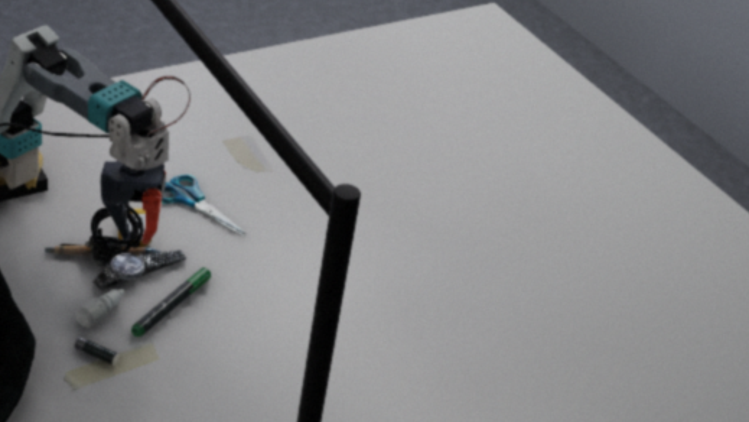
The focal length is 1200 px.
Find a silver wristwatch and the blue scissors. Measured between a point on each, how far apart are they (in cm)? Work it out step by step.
Silver wristwatch: pixel (126, 265), depth ≈ 138.1 cm
Blue scissors: pixel (184, 194), depth ≈ 150.7 cm
Offset across the image ≈ 9.6 cm
Depth offset = 150.7 − 138.1 = 12.6 cm
Total distance = √(offset across the image² + depth offset²) = √(9.6² + 12.6²) = 15.8 cm
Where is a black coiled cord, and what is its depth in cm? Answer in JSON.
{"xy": [136, 226], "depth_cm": 134.4}
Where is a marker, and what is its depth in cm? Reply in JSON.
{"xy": [168, 304], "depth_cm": 134.0}
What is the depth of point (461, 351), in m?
1.35
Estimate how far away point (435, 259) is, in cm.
147.5
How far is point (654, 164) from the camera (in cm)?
169.0
